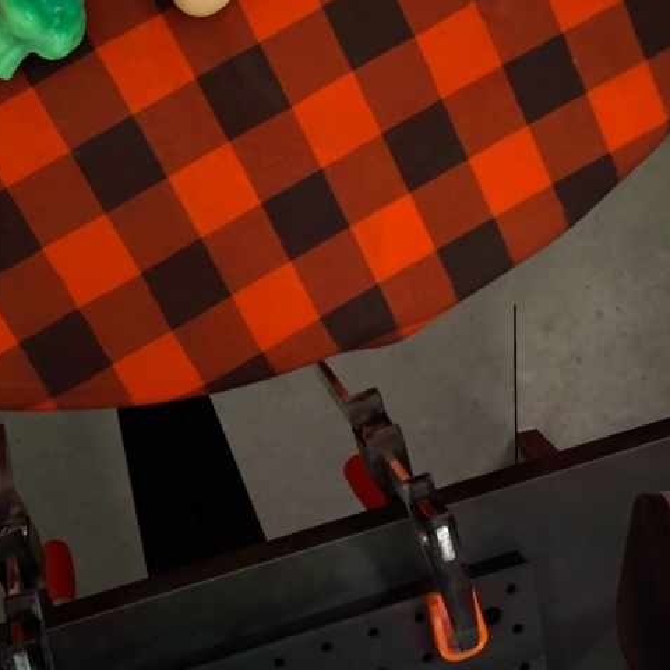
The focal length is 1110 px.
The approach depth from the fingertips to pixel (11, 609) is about 29.0 centimetres.
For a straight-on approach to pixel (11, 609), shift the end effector 11.5 centimetres to the left and 29.2 centimetres down.
